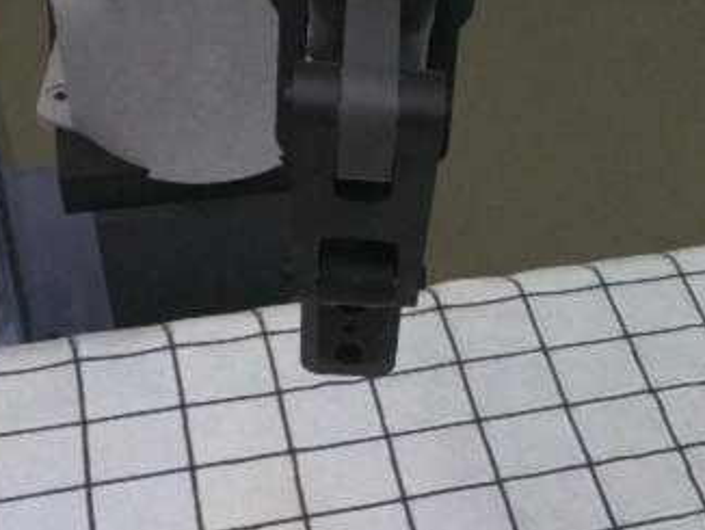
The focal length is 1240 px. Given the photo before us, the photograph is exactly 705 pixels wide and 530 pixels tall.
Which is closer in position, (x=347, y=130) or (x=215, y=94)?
(x=347, y=130)

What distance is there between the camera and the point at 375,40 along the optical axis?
0.677 ft

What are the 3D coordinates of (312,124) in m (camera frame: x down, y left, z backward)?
(-0.022, 0.006, -0.200)

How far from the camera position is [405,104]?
0.198 metres

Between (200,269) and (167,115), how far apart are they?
107 millimetres

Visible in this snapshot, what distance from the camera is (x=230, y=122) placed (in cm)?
69.3

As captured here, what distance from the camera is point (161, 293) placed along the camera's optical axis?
2.501 feet

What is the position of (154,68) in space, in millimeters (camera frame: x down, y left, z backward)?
(-103, 103, -672)

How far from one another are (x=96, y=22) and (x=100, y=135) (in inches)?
2.74

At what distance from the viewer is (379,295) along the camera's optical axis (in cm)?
23.8

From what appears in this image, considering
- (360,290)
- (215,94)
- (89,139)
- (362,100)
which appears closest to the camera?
(362,100)

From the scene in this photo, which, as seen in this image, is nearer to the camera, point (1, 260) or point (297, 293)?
point (297, 293)

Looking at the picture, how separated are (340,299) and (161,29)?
0.445m

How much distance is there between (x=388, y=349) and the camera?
28.5 centimetres

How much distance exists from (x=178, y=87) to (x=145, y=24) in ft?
0.123

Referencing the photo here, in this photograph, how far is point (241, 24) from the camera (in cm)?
66.2

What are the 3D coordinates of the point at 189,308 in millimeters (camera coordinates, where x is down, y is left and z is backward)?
(27, 99, -776)

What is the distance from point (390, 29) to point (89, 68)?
1.679 ft

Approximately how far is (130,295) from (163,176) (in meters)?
0.089

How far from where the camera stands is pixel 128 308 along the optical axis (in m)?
0.766

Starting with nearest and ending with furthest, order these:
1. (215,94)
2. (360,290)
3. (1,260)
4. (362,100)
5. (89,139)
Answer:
(362,100)
(360,290)
(215,94)
(89,139)
(1,260)

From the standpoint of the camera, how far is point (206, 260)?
2.462 feet

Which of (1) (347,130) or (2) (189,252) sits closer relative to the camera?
(1) (347,130)
